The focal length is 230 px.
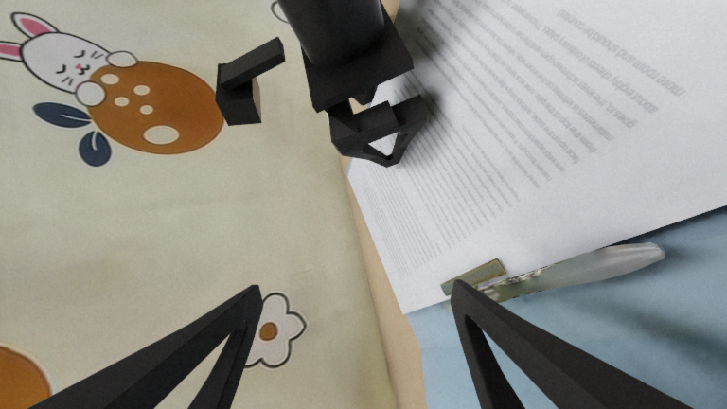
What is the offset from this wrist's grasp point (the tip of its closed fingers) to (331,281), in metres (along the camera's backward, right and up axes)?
(-0.251, -0.046, -0.079)

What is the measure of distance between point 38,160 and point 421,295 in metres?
0.43

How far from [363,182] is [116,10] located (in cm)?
39.2

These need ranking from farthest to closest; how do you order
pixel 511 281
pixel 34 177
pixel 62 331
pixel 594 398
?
pixel 34 177 → pixel 62 331 → pixel 511 281 → pixel 594 398

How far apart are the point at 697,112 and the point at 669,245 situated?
4.8 cm

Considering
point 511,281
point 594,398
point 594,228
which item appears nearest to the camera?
point 594,398

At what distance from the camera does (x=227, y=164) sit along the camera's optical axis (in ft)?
1.08

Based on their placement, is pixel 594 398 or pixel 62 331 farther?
pixel 62 331

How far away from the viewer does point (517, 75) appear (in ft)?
0.38

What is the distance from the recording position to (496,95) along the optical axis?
0.13m

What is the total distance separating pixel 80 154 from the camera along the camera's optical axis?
0.26 metres

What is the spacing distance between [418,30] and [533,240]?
16.2 cm

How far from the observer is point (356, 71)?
14.3cm

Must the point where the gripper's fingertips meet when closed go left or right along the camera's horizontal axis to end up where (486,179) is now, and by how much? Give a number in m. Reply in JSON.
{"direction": "right", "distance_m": 0.079}

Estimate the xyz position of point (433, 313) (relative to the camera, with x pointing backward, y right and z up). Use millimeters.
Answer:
(-231, 70, -110)

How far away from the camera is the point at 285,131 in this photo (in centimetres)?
38.0

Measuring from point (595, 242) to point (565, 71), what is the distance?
7.4 centimetres

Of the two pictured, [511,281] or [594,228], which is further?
[511,281]

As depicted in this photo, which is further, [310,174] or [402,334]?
[310,174]

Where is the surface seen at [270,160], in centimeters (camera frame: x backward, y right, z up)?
(-35.8, -14.5, 6.8)

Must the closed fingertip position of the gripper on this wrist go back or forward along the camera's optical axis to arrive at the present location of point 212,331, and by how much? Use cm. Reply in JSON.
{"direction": "back", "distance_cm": 3.4}

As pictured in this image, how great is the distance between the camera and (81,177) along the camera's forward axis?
0.26 m

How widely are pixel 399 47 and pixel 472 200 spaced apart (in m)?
0.11

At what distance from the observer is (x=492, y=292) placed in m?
0.14

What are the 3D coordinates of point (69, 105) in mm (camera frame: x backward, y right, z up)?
(-259, -330, 111)

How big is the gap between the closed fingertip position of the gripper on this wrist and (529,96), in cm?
12.6

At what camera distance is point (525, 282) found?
0.12m
